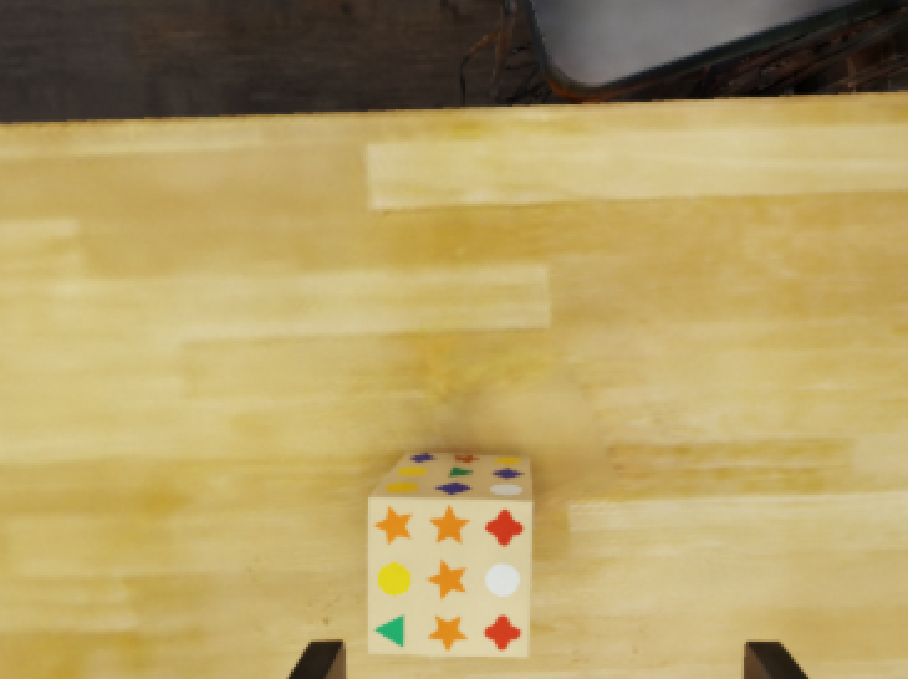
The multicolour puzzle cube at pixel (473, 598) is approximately 2.2 inches in width.
